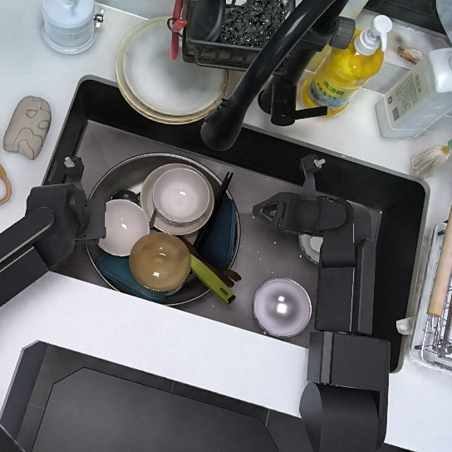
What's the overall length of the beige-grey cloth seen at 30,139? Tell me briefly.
Around 10.6cm long.
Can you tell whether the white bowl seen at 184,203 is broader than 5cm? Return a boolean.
true
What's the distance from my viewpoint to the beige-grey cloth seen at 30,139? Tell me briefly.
104.0cm.
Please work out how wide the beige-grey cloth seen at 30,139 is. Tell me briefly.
Probably around 6.6cm.
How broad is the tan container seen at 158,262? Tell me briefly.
Approximately 11.9cm.
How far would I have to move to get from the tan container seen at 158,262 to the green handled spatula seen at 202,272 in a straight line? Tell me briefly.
~8.9cm
